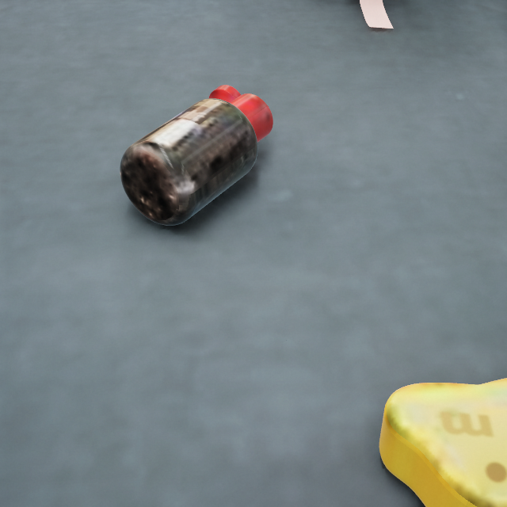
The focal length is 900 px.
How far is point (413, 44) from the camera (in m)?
0.683
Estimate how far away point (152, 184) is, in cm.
48.0
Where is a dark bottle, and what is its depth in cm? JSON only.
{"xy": [218, 127], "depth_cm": 49.3}
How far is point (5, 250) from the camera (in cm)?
48.1
